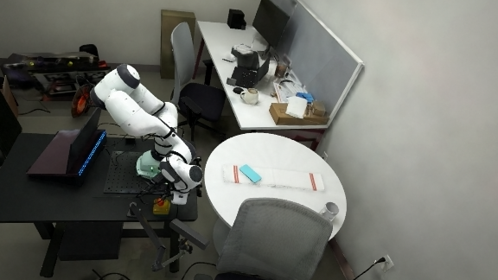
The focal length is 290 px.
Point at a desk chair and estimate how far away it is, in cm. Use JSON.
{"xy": [191, 104], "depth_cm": 235.7}
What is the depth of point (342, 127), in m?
2.265
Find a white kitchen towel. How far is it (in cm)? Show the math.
Location: (309, 182)
Opposite edges: (223, 173), (323, 182)
Size in pixels = sqrt((323 - 223)^2 + (182 - 173)^2) = 100 px
Actual size ≈ 65.8 cm
Depth = focal length * actual size / size in pixels = 290 * 65.8 / 100 = 190.8 cm
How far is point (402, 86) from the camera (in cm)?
174.0
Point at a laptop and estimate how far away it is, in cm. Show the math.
Location: (67, 143)
Opposite edges: (51, 176), (101, 113)
Size in pixels = sqrt((101 - 51)^2 + (176 - 113)^2) = 80 px
Actual size ≈ 40.7 cm
Depth = focal length * actual size / size in pixels = 290 * 40.7 / 80 = 147.5 cm
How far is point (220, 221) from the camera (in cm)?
240.4
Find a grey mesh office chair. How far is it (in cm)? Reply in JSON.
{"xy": [280, 231], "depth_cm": 140.8}
